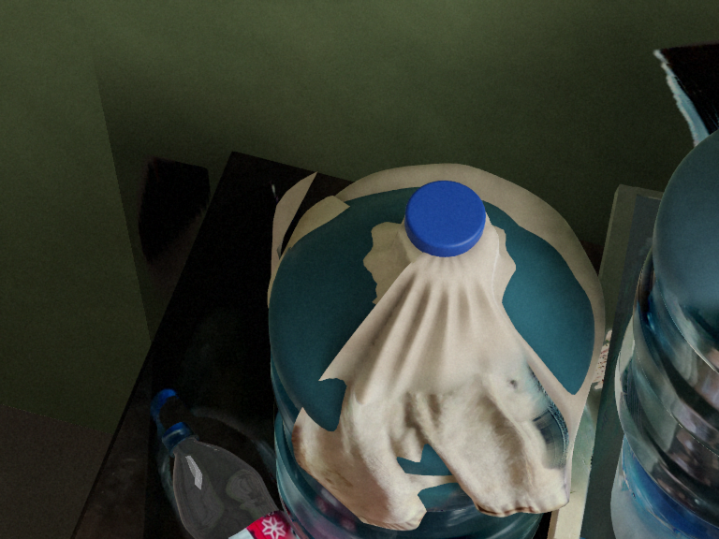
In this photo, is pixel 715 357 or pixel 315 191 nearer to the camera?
pixel 715 357

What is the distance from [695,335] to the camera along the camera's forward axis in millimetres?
1083

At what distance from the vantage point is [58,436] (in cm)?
244.3

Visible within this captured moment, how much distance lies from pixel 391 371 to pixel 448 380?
0.143 feet

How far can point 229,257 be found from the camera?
165.5 centimetres

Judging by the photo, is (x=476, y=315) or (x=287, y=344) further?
(x=287, y=344)

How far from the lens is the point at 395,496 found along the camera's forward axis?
1213mm

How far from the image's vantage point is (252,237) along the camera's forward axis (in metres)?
1.669

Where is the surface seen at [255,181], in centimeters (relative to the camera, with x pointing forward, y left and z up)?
(170.7, 11.5, 9.8)

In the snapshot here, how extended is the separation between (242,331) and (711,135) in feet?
2.017

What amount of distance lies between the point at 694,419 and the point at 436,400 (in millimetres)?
193

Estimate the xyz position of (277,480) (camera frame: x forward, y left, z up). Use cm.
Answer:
(148.2, 7.9, -20.3)

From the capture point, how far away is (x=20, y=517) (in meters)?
2.365

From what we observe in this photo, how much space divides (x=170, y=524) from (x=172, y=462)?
6.5 cm

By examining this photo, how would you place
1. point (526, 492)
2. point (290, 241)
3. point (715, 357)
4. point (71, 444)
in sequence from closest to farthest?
point (715, 357) < point (526, 492) < point (290, 241) < point (71, 444)

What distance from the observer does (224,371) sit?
1.584 metres

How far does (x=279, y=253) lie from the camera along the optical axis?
4.211 ft
